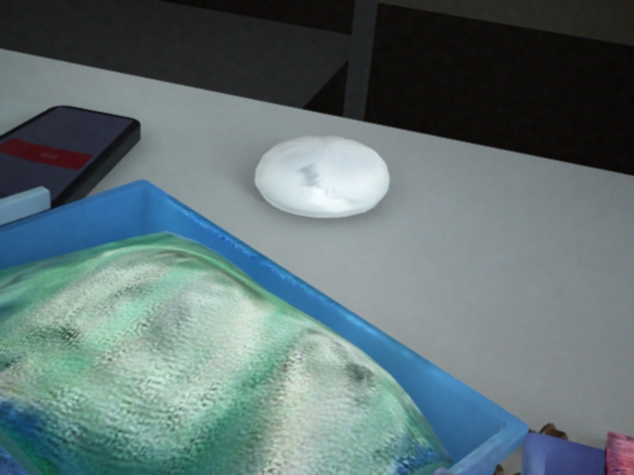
hey which is further back, the spot at pixel column 336, row 210 or the spot at pixel column 59, row 365 -> spot at pixel column 336, row 210
Distance of the spot at pixel column 30, row 363 from camera < 20 inches? Answer yes or no. -> yes
Is the camera more than 20 inches away from the spot at pixel column 133, row 277? Answer yes or no. -> no
